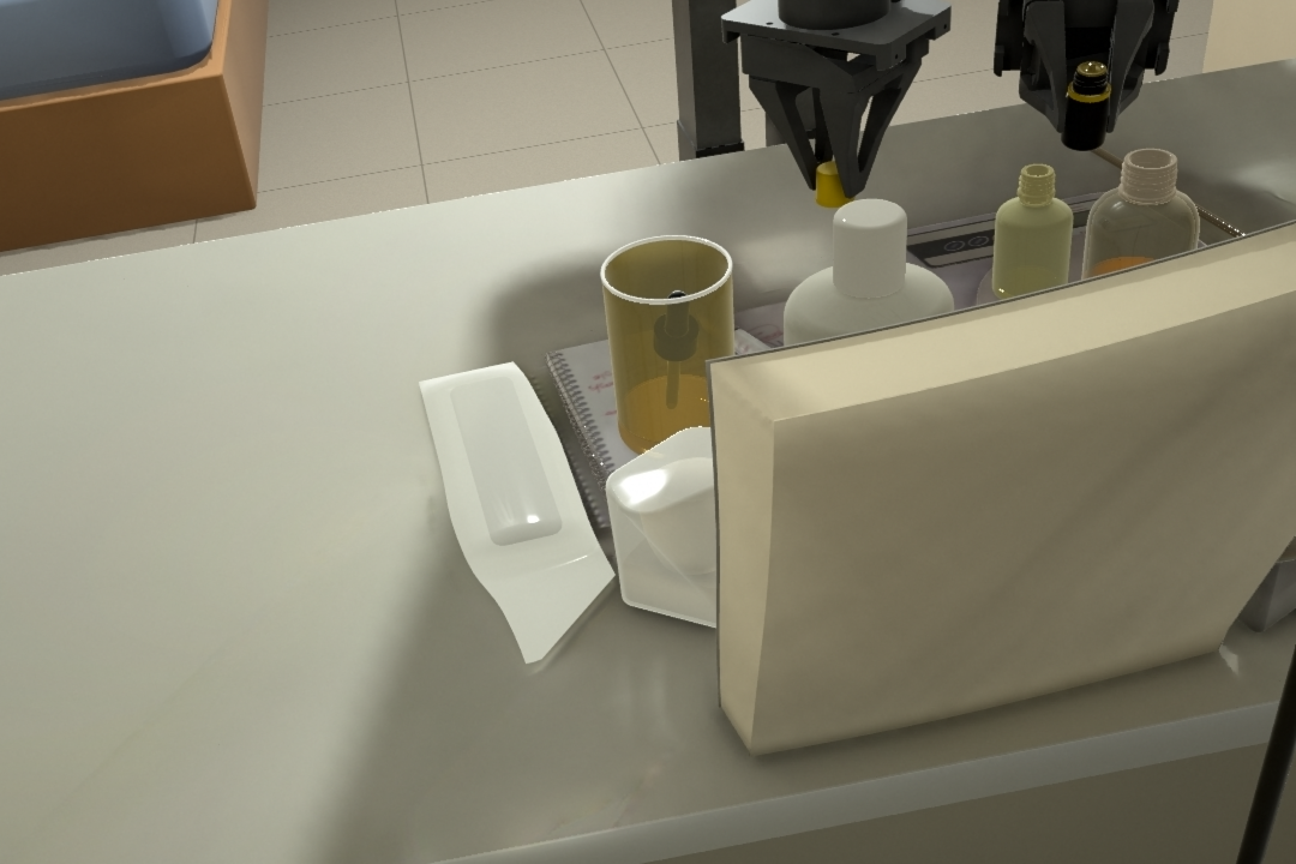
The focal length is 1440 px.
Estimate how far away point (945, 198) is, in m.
0.983
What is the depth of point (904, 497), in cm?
43.5
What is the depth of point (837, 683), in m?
0.544
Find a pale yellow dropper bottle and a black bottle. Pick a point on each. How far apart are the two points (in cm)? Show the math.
Pale yellow dropper bottle: at (1037, 259), depth ≈ 77.5 cm
Black bottle: at (1086, 132), depth ≈ 82.7 cm
Difference across the image ≈ 9.2 cm
Depth difference = 82.7 - 77.5 = 5.2 cm
Distance = sqrt(difference across the image^2 + depth difference^2) = sqrt(9.2^2 + 5.2^2) = 10.6 cm
